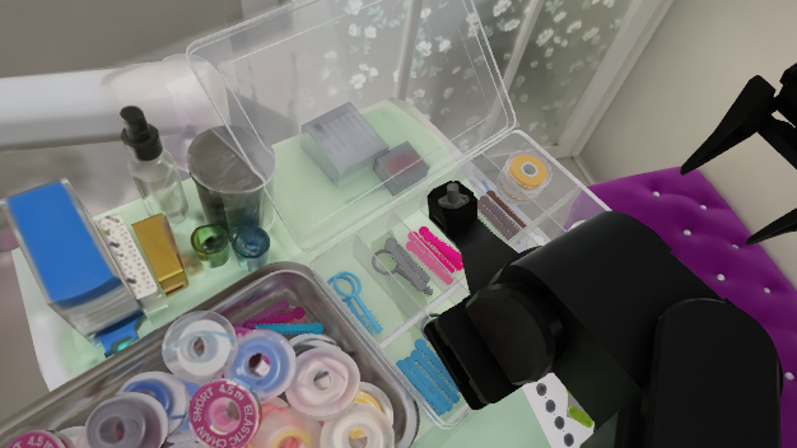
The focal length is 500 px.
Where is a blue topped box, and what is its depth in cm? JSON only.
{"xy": [68, 227], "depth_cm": 34.3}
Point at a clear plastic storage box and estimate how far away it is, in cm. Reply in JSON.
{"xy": [387, 99], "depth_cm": 46.8}
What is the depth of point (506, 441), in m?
0.451
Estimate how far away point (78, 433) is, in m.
0.357
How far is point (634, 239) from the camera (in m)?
0.225
